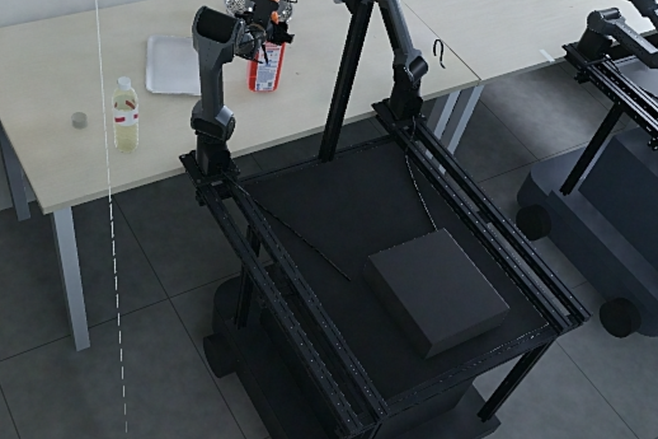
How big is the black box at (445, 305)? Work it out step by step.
Physical size ~ 26.9 cm
Endpoints: (402, 244), (469, 339)
Size in the image = sqrt((469 - 402)**2 + (339 - 244)**2) = 116 px
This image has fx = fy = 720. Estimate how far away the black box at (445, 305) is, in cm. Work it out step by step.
Depth = focal length * physical size / size in the image = 720 * 26.9 / 116 = 167.0 cm
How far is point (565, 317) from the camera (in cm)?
170.7
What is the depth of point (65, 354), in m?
2.317
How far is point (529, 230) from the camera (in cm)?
287.6
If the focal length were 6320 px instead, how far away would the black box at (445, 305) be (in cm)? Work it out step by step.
Depth = focal length * physical size / size in the image = 6320 * 26.9 / 116 = 1465.6 cm
